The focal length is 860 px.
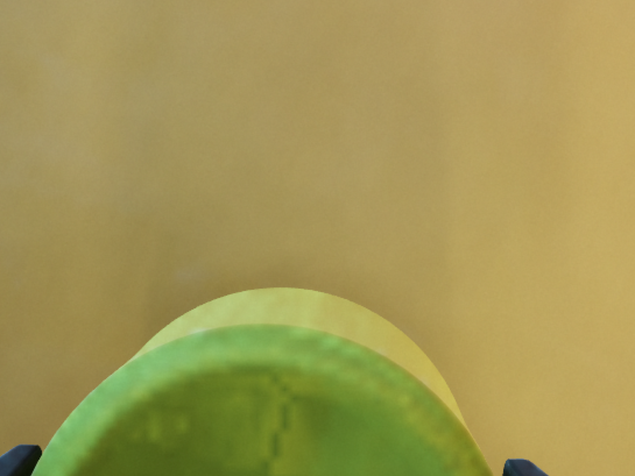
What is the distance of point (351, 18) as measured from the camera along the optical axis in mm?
223

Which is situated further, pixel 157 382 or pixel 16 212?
pixel 16 212

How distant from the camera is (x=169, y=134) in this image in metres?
0.22

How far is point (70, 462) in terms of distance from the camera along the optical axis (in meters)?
0.09

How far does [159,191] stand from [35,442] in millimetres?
68

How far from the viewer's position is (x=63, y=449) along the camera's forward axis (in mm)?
90

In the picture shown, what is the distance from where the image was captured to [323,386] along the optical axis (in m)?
0.09

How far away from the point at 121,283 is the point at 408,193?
0.245 feet

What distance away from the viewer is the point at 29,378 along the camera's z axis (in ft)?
0.68

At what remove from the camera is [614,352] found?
0.21m

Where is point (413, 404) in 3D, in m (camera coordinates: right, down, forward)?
(0.010, 0.018, 0.091)

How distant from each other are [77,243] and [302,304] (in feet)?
0.32

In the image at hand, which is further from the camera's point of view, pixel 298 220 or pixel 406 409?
pixel 298 220

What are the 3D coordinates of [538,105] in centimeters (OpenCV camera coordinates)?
(5.6, -3.4, 22.1)

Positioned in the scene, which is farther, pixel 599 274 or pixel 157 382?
pixel 599 274

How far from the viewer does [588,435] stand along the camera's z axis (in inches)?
8.25

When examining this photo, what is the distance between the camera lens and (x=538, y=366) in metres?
0.21

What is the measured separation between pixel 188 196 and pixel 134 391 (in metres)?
0.13

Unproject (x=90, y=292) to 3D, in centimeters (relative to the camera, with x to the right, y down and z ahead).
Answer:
(-5.6, 1.4, 21.0)
